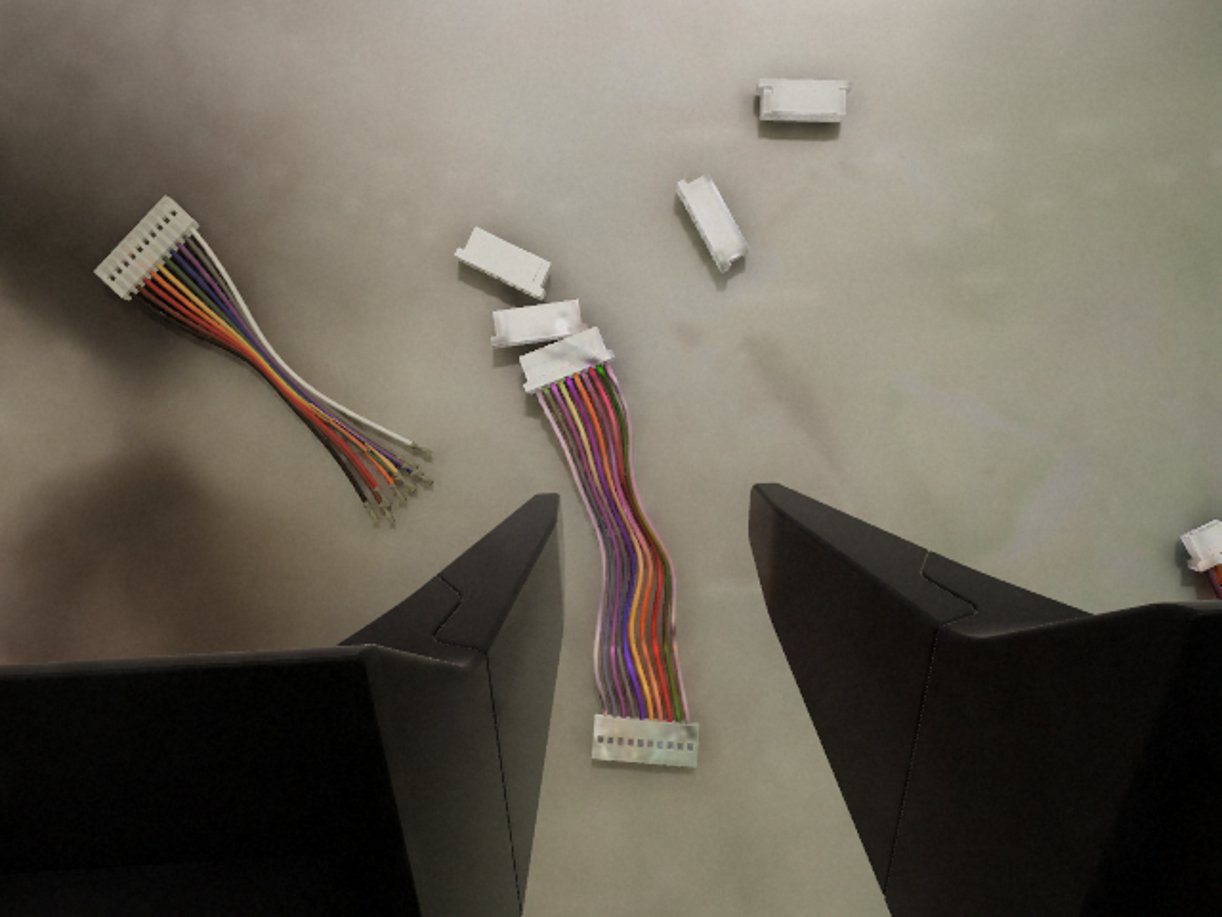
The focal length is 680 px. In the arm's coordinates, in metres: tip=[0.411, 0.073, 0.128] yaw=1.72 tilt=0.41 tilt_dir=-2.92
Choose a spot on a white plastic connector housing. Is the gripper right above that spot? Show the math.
White plastic connector housing: at (524, 272)
Going straight down, the gripper lands at: (642, 497)
Error right in the picture ~ -0.027 m
Error up in the picture ~ 0.057 m
Picture right, in the arm's axes = (cos(yaw), sin(yaw)) = (cos(1.72), sin(1.72)) = (-0.149, 0.989)
Picture up, in the arm's axes = (-sin(yaw), cos(yaw)) = (-0.989, -0.149)
Move = error right * picture right + error up * picture up = -0.027 * (-0.149, 0.989) + 0.057 * (-0.989, -0.149) = (-0.052, -0.035) m
Target = tip + move = (0.411, 0.073) + (-0.052, -0.035) = (0.359, 0.038) m
Distance to move = sqrt((-0.052)**2 + (-0.035)**2) = 0.063 m
Lined up (within 0.02 m)? 0.063 >= 0.02, so no
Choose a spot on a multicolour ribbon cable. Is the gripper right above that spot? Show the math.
Multicolour ribbon cable: at (142, 260)
Going straight down, the gripper lands at: (642, 497)
Error right in the picture ~ -0.121 m
Error up in the picture ~ 0.065 m
Picture right, in the arm's axes = (cos(yaw), sin(yaw)) = (cos(1.72), sin(1.72)) = (-0.149, 0.989)
Picture up, in the arm's axes = (-sin(yaw), cos(yaw)) = (-0.989, -0.149)
Move = error right * picture right + error up * picture up = -0.121 * (-0.149, 0.989) + 0.065 * (-0.989, -0.149) = (-0.046, -0.129) m
Target = tip + move = (0.411, 0.073) + (-0.046, -0.129) = (0.365, -0.056) m
Distance to move = sqrt((-0.046)**2 + (-0.129)**2) = 0.137 m
Lined up (within 0.02 m)? 0.137 >= 0.02, so no
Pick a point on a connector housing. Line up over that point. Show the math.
Connector housing: at (791, 104)
Going straight down, the gripper lands at: (642, 497)
Error right in the picture ~ 0.040 m
Error up in the picture ~ 0.094 m
Picture right, in the arm's axes = (cos(yaw), sin(yaw)) = (cos(1.72), sin(1.72)) = (-0.149, 0.989)
Picture up, in the arm's axes = (-sin(yaw), cos(yaw)) = (-0.989, -0.149)
Move = error right * picture right + error up * picture up = 0.040 * (-0.149, 0.989) + 0.094 * (-0.989, -0.149) = (-0.099, 0.026) m
Target = tip + move = (0.411, 0.073) + (-0.099, 0.026) = (0.312, 0.099) m
Distance to move = sqrt((-0.099)**2 + 0.026**2) = 0.102 m
Lined up before the move (within 0.02 m)? 0.102 >= 0.02, so no
